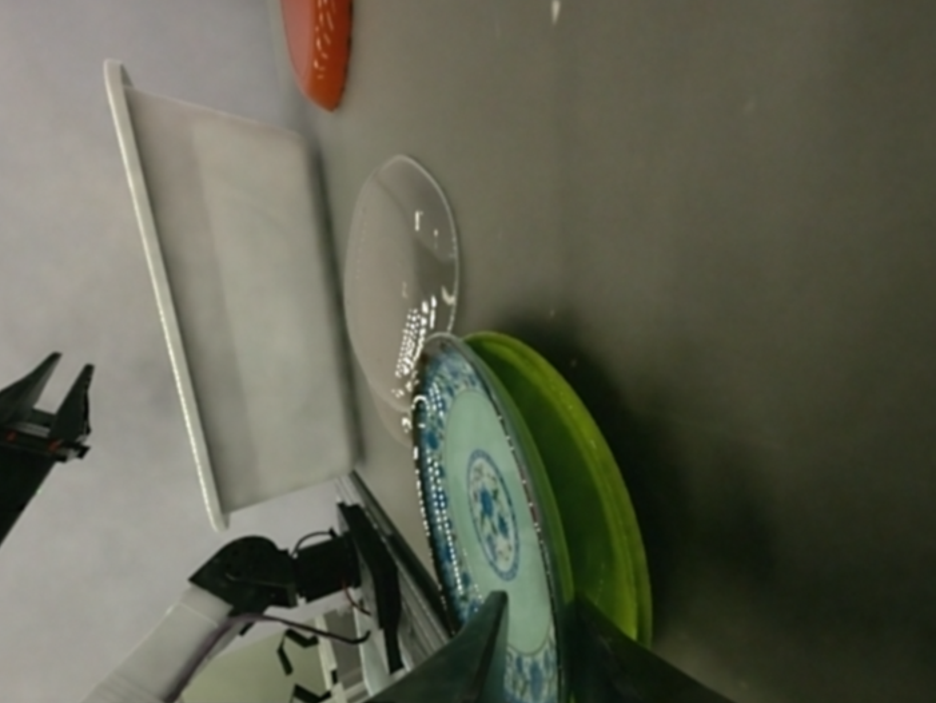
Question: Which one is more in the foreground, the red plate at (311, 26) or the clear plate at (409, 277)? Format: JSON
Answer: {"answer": "clear plate"}

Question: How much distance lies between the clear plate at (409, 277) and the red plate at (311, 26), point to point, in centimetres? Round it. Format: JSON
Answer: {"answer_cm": 22}

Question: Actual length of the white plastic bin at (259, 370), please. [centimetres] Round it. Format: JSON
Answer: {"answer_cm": 37}

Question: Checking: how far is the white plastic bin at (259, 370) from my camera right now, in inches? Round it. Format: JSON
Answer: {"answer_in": 16}

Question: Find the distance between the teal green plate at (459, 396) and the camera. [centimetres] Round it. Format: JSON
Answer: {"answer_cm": 17}

